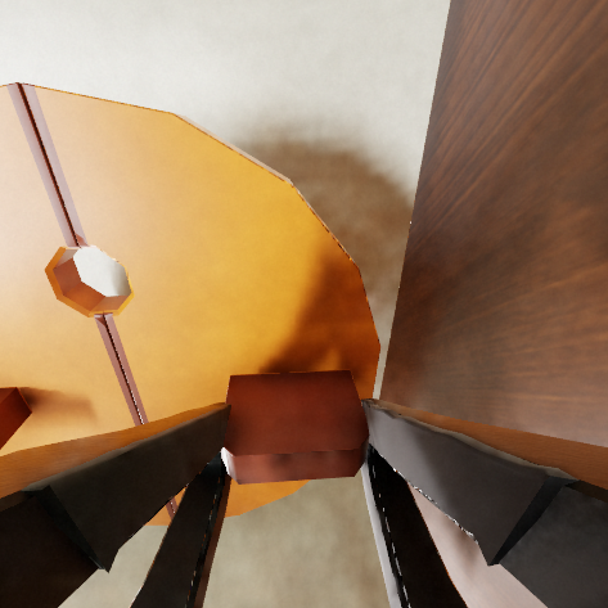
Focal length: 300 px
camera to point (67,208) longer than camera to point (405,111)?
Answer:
Nope.
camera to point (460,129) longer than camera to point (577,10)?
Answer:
Yep.
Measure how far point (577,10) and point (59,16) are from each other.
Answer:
13.9 cm.
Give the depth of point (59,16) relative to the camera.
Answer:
8.7 cm.
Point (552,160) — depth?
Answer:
8.0 cm.
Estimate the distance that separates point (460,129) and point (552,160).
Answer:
4.7 cm.
